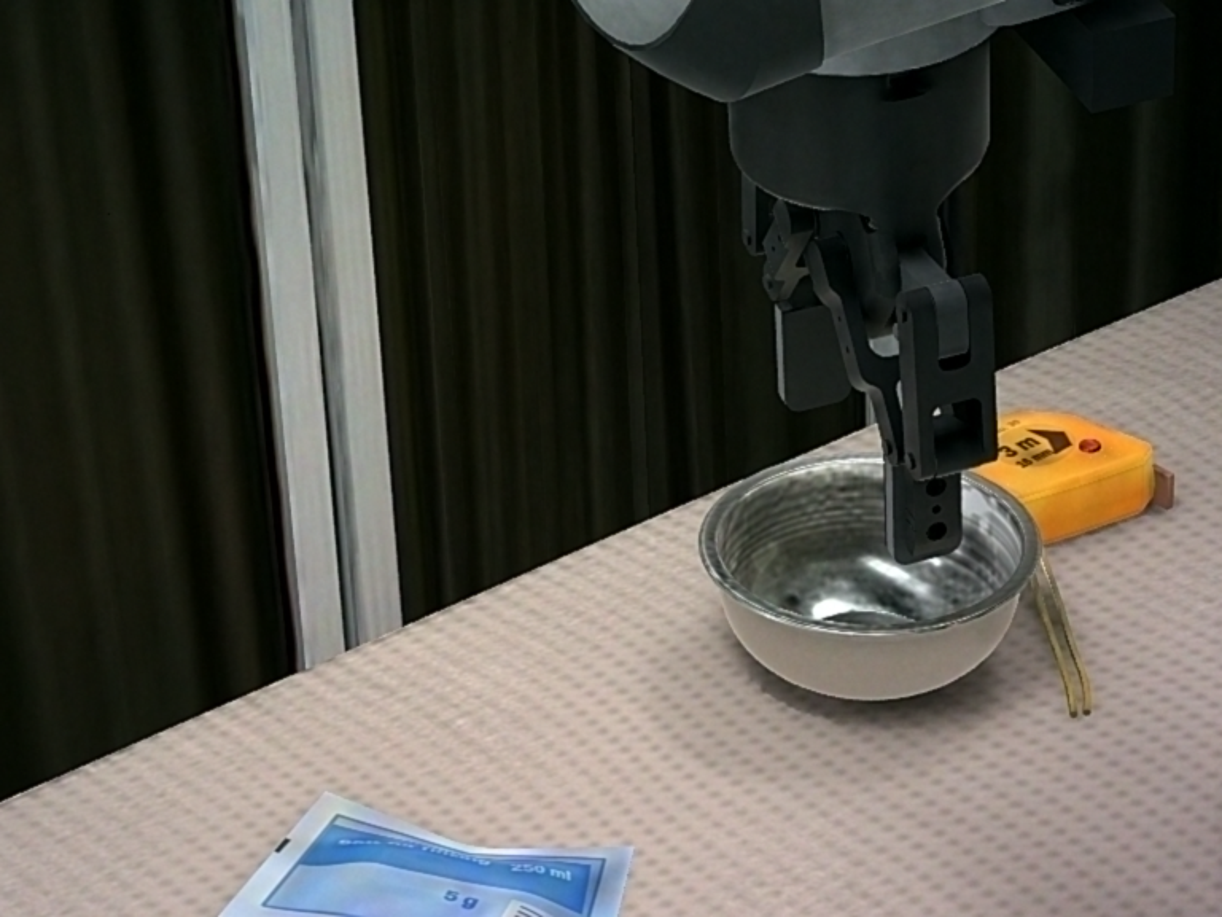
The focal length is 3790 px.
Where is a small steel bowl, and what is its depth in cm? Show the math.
Pixel: (930, 624)
Edge pixels: (698, 541), (1016, 606)
Apparent span = √((1016 - 698)² + (606 - 541)²) = 325 px
True span ≈ 12.8 cm
Depth = focal length · true span / apparent span = 3790 · 12.8 / 325 = 149.3 cm
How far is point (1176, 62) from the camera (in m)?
2.24
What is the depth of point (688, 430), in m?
2.10
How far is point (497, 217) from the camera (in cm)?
184.0
